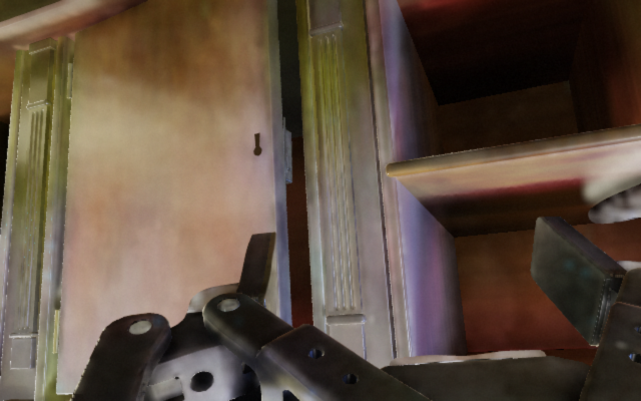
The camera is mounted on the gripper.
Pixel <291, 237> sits 0.511 m from the camera.
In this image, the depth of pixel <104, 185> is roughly 0.287 m.
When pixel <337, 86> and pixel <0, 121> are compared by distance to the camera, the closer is pixel <337, 86>.
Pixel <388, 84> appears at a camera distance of 0.245 m.
